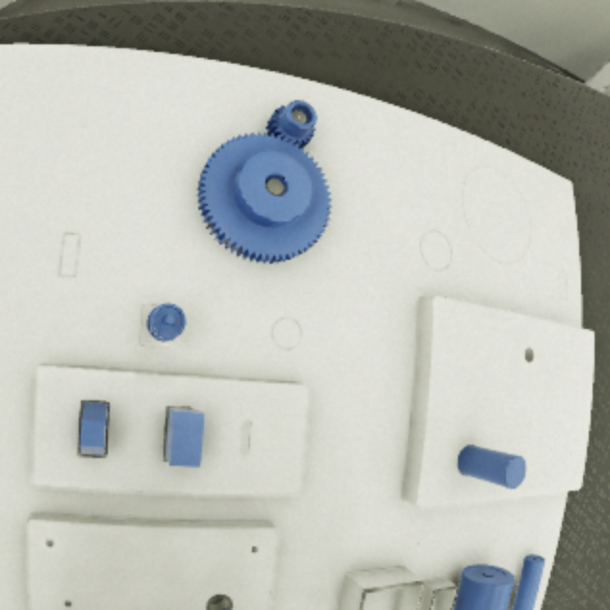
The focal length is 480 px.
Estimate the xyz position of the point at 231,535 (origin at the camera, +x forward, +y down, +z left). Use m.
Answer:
(0.187, 0.100, 0.029)

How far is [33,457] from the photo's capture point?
0.160 meters

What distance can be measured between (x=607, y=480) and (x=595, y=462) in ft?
0.094

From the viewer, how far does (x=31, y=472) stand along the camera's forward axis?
6.50 inches

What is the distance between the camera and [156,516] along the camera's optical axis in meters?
0.184

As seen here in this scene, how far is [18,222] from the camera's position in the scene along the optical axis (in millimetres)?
176

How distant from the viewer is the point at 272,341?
0.700 feet

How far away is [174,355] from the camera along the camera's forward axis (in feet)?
0.642

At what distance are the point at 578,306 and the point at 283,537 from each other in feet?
0.834

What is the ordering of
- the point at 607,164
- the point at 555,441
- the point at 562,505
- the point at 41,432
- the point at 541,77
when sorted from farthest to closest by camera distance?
the point at 607,164 → the point at 541,77 → the point at 562,505 → the point at 555,441 → the point at 41,432

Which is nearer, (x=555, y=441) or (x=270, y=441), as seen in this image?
(x=270, y=441)

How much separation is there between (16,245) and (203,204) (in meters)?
0.083

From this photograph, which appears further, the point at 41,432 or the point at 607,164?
the point at 607,164

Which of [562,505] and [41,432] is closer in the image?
[41,432]

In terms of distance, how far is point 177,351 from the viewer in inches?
7.73

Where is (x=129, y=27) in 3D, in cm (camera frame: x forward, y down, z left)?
(21.3, -15.1, 8.3)

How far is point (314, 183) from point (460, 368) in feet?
0.383

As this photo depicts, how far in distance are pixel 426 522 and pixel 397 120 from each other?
222 millimetres

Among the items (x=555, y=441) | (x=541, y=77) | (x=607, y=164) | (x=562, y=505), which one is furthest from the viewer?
(x=607, y=164)

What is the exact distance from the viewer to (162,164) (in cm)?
20.4

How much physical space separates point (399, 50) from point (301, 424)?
0.238 metres

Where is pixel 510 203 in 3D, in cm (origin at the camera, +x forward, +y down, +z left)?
(28.8, -6.8, -13.5)

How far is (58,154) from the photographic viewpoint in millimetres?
186
